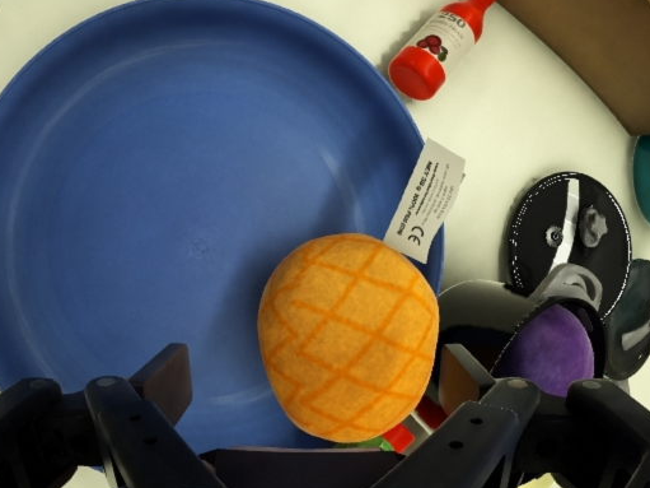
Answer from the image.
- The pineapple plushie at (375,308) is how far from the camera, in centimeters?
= 15.6
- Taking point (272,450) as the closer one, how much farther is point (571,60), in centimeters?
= 20.5
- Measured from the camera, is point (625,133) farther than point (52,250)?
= Yes.
